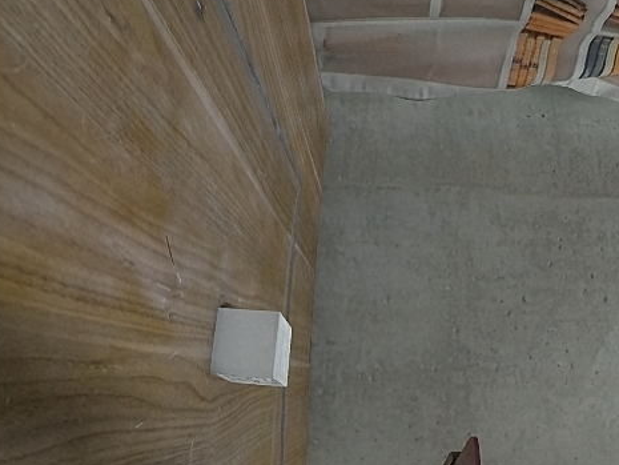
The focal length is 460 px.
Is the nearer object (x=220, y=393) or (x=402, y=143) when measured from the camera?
(x=220, y=393)

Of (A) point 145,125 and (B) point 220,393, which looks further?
(B) point 220,393

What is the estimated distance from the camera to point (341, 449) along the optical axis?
2.570ft

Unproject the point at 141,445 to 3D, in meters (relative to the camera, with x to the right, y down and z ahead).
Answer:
(-0.101, 0.120, 0.238)

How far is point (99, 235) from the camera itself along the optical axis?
209 millimetres

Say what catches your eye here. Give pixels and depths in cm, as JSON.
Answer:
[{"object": "white cube", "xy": [250, 347], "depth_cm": 35.3}]

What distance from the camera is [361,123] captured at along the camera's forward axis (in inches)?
38.54

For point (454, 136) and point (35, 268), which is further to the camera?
point (454, 136)

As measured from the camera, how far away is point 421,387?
31.44 inches

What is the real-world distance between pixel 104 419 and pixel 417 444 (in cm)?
70.0

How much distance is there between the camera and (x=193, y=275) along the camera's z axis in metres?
0.325

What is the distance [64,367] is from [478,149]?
35.88 inches

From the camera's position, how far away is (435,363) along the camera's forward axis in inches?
31.82

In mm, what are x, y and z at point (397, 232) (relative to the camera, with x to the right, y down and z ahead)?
(172, 0, 894)

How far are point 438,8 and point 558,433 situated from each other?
0.800 m

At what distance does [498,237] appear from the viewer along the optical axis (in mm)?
863

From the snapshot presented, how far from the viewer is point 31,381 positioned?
156mm

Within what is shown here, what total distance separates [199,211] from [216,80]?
103 mm
